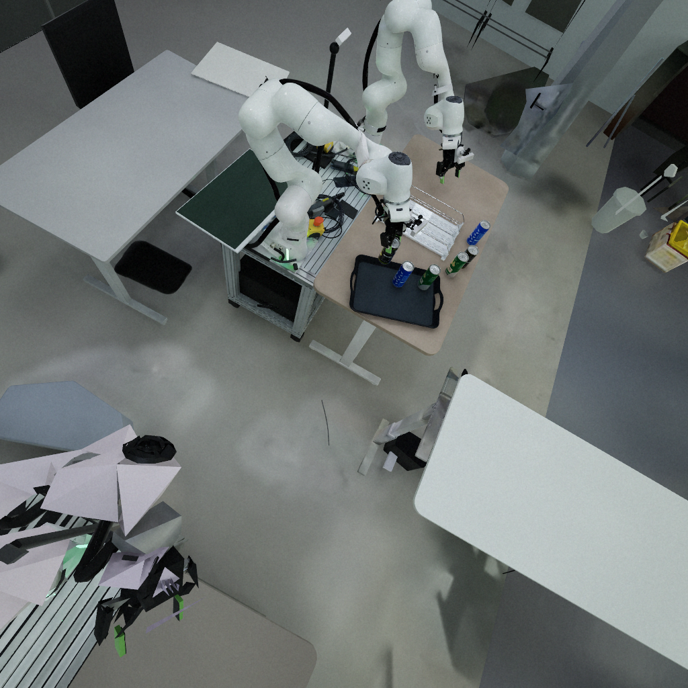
Judge whether the white rectangular panel at (251, 75) lies more than 3 m away from the camera. Answer yes or no.
No.
Judge whether the surface at (174, 275) lies more than 1 m away from the camera. Answer yes or no.
Yes.
Judge whether the white can dispenser rack at (447, 233) lies more than 3 m away from the camera. Answer yes or no.
No.
Judge whether the surface at (156, 292) lies more than 4 m away from the camera. Answer yes or no.
No.
Judge whether the surface at (286, 108) lies more than 2 m away from the camera. Answer yes or no.
No.
Judge whether the surface at (238, 569) lies more than 2.9 m away from the camera. Answer yes or no.
No.
Work out how far the surface at (92, 109) is from the camera's viewpoint. In m, please. Answer in a sentence.
From where the picture was taken, the surface at (92, 109) is about 1.72 m away.
Can you estimate how far the white can dispenser rack at (447, 233) is from the white rectangular panel at (251, 75)? In m, please. Answer in a sentence.
The actual distance between the white rectangular panel at (251, 75) and the white can dispenser rack at (447, 233) is close to 1.39 m.
